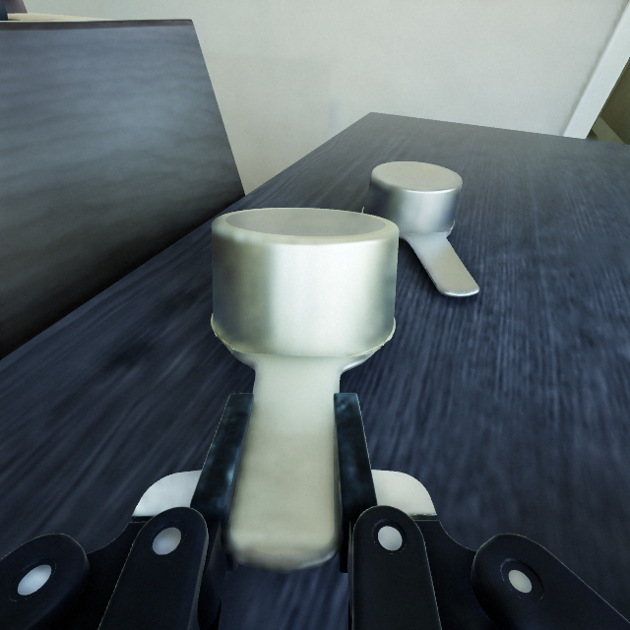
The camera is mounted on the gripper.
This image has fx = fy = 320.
Operator: If I'm looking through this camera, how far away is the point at (57, 24)? Reply in plain English.
Robot: Looking through the camera, the point at (57, 24) is about 7 in away.
Operator: Give the 3D distance separating the metal measuring cup at (407, 184) and the point at (253, 37). Reply in plain English.
Robot: distance from the metal measuring cup at (407, 184) to the point at (253, 37) is roughly 53 in
Operator: Report the depth value at the point at (164, 117). Reply in plain English.
Robot: From where the picture was taken, the point at (164, 117) is about 9 in away.
Operator: Which object has the greater depth, the metal measuring cup at (407, 184) or the point at (253, 37)? Reply in plain English.
Robot: For the metal measuring cup at (407, 184) versus the point at (253, 37), the deeper object is the point at (253, 37).
Operator: Between the point at (580, 358) and the point at (33, 274), what's the distance? Reply in plain English.
Robot: The straight-line distance between the point at (580, 358) and the point at (33, 274) is 12 in.
Operator: Distance from the point at (164, 117) to the point at (267, 216)? Reply in plain English.
Robot: The point at (267, 216) and the point at (164, 117) are 6 in apart.
Operator: Compare the point at (528, 284) with the point at (267, 216): which one is closer to the camera? Reply in plain English.
Robot: The nearer to the camera, of the point at (528, 284) and the point at (267, 216), is the point at (267, 216).
Operator: camera to the point at (580, 358) distance pls
Reply in plain English.
Robot: The point at (580, 358) lies at roughly 6 in from the camera.
